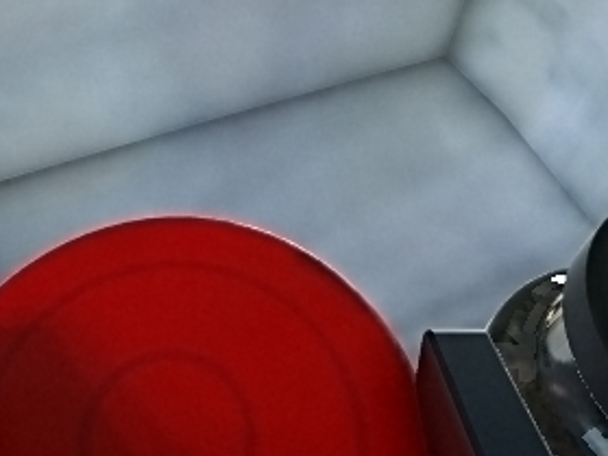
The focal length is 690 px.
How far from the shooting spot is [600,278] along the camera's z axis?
0.427 ft

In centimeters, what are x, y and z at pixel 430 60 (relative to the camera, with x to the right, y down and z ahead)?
(5.2, -7.1, 29.1)

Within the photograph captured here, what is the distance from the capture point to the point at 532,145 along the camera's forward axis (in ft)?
0.88

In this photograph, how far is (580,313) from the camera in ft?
0.43

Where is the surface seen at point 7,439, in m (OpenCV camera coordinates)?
(-0.035, 0.025, 0.082)

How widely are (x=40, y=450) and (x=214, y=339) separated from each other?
0.02 meters

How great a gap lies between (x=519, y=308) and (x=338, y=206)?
88mm

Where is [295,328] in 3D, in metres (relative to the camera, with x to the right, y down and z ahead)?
(-0.001, 0.012, 0.093)

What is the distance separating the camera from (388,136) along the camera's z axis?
265 millimetres

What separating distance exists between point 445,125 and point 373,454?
7.95 inches

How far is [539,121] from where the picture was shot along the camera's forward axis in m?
0.26

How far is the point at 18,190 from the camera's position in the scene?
0.23 meters

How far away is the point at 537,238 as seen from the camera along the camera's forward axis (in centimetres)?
24.7

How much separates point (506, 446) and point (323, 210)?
0.17 meters

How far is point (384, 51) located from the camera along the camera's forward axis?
273 mm

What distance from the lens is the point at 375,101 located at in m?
0.27
